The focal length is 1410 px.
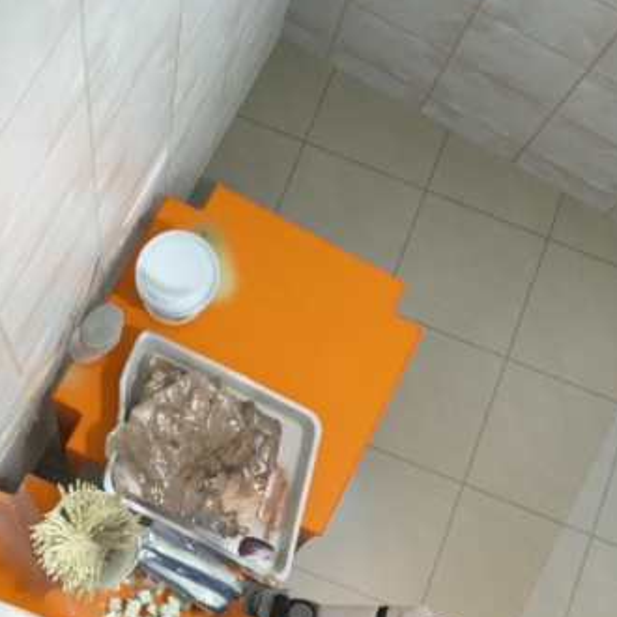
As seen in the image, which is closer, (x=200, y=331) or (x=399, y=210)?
(x=200, y=331)

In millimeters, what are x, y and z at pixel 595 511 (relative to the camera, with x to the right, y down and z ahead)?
(794, 561, 3964)

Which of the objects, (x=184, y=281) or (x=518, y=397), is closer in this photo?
(x=184, y=281)

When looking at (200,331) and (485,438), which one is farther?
(485,438)

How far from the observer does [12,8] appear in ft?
4.871

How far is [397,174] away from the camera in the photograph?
4.111 m

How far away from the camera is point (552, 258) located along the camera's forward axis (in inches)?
161.85

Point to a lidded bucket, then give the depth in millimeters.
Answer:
(182, 292), 3053 millimeters

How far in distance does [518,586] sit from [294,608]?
1.320 metres

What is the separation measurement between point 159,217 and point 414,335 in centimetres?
64.6

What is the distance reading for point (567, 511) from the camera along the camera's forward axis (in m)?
3.955

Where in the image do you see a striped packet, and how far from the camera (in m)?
[221, 574], 2.977 m

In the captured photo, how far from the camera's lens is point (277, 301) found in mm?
3238

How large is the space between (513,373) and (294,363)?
1.016m

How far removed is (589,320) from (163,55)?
1978mm

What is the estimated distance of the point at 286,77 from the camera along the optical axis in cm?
413.6

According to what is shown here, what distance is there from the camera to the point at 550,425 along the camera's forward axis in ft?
13.131

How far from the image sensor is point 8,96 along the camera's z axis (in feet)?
5.409

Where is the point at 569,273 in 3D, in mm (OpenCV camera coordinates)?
(753, -101, 4107)

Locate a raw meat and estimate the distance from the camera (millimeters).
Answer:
(214,444), 3089 millimeters
